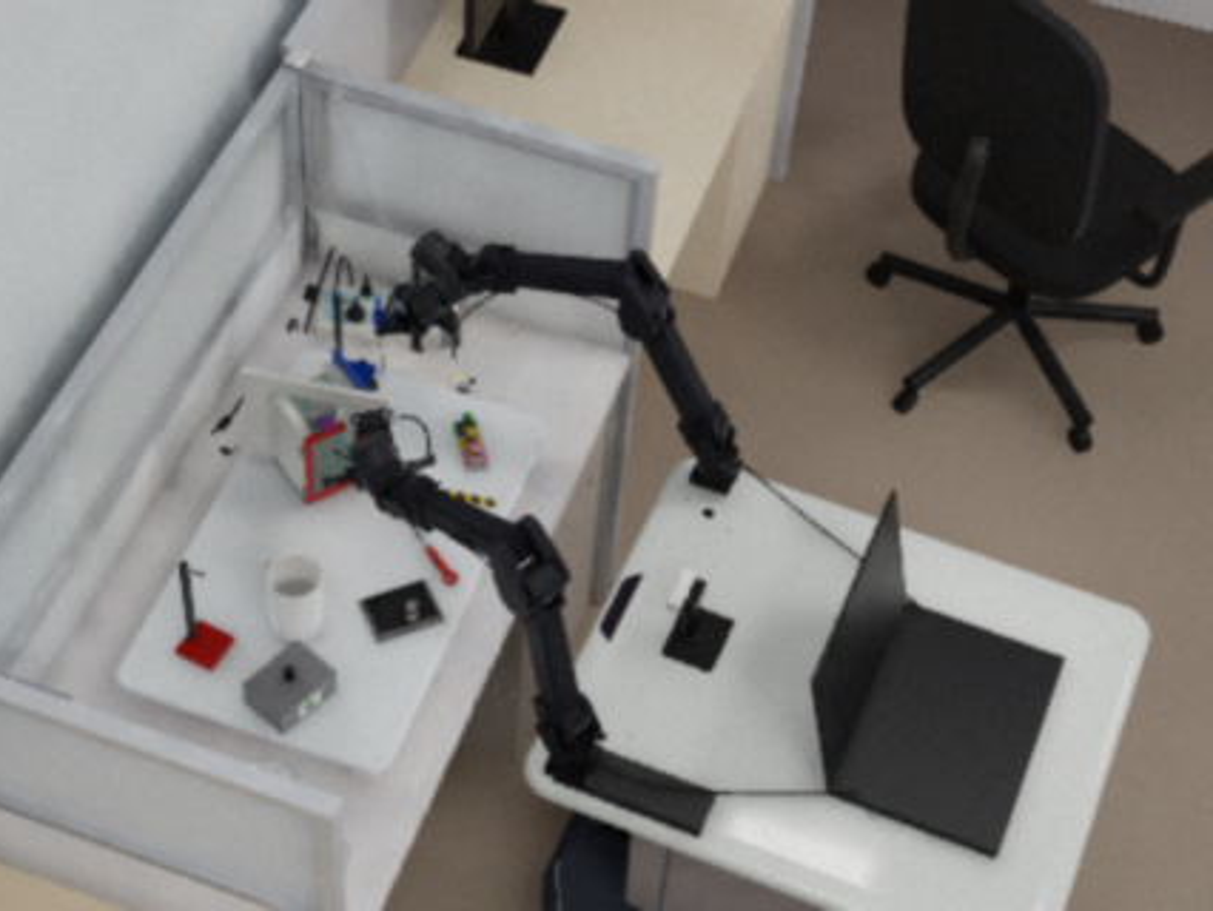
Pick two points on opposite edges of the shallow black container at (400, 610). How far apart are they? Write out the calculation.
Physical size ≈ 11.0 cm
Edge pixels: (367, 622), (435, 599)
Apparent size = √((435 - 367)² + (622 - 599)²) = 72 px
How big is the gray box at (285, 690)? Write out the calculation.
Physical size ≈ 12.3 cm
Edge pixels: (257, 714), (321, 660)
Apparent size = √((321 - 257)² + (714 - 660)²) = 84 px
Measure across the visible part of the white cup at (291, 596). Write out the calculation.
Physical size ≈ 8.0 cm
Edge pixels: (267, 596), (321, 596)
Apparent size = 321 - 267 = 54 px
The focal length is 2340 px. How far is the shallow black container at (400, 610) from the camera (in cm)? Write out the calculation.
Depth = focal length · physical size / apparent size = 2340 · 11.0 / 72 = 357.5 cm
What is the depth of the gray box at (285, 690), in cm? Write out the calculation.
Depth = focal length · physical size / apparent size = 2340 · 12.3 / 84 = 342.6 cm
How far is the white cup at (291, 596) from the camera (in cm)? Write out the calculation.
Depth = focal length · physical size / apparent size = 2340 · 8.0 / 54 = 346.7 cm
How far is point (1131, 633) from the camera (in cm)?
364.3
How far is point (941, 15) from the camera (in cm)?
423.9
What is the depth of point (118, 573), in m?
3.685
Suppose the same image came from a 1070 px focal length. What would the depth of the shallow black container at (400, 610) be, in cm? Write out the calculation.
Depth = focal length · physical size / apparent size = 1070 · 11.0 / 72 = 163.5 cm
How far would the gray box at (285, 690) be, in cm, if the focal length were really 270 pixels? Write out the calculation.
Depth = focal length · physical size / apparent size = 270 · 12.3 / 84 = 39.5 cm
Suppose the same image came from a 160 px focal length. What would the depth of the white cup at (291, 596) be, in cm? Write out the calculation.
Depth = focal length · physical size / apparent size = 160 · 8.0 / 54 = 23.7 cm
